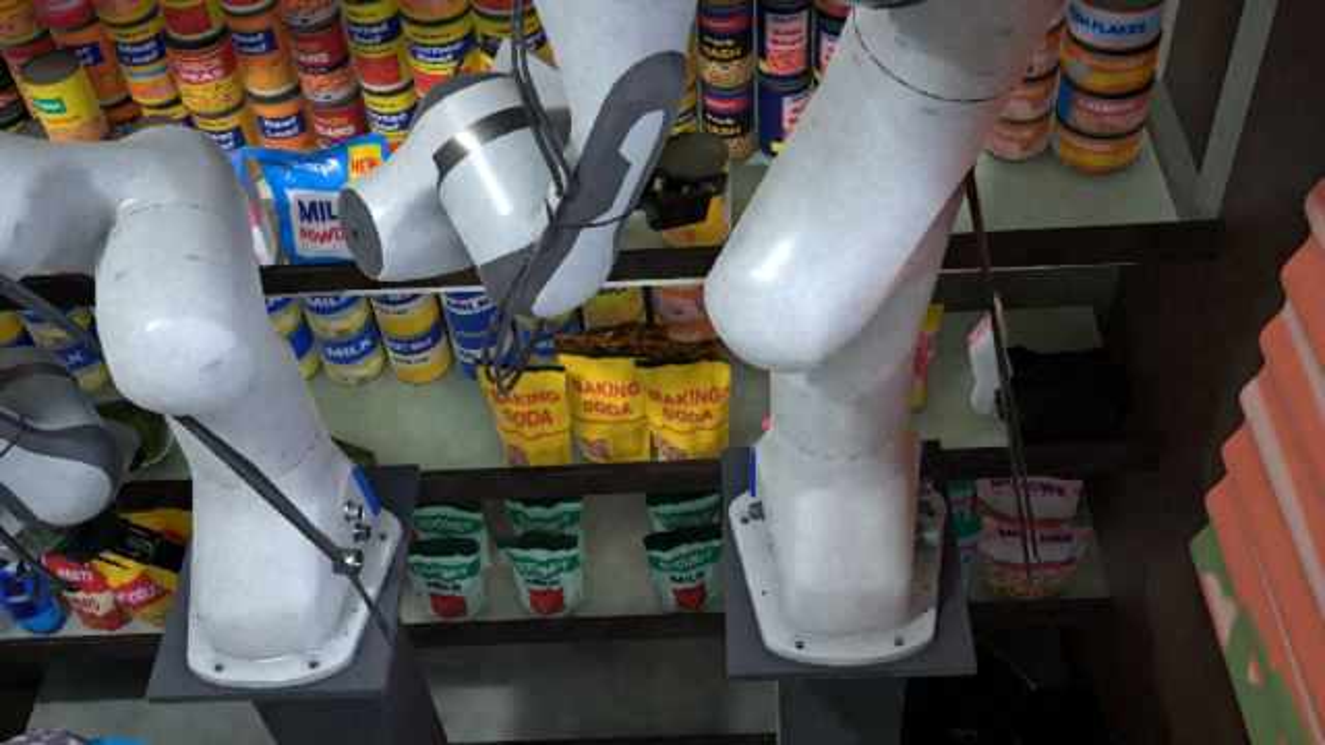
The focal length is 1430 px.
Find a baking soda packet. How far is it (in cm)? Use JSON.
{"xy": [593, 394], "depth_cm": 145.1}
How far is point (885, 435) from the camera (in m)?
1.10
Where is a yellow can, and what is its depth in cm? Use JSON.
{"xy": [48, 92], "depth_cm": 126.1}
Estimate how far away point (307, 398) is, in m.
1.15
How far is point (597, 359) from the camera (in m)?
1.42
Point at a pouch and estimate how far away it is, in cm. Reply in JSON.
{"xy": [549, 594], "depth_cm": 170.9}
